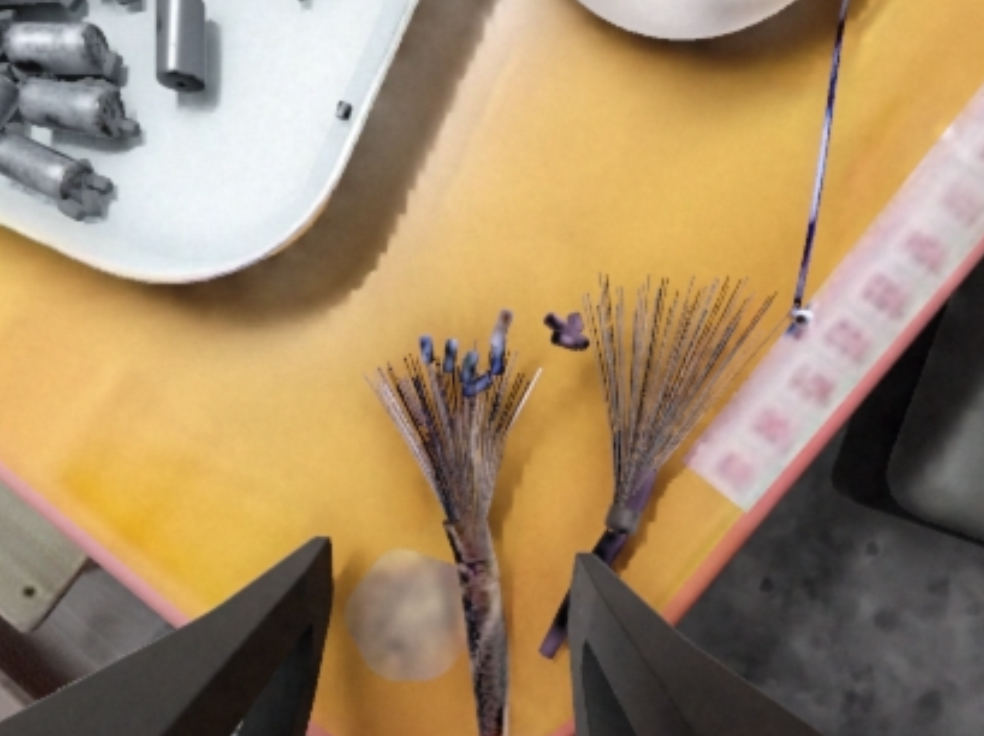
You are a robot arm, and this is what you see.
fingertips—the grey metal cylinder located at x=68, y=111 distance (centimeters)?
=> 10.4
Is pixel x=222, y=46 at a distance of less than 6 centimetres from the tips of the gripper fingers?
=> no
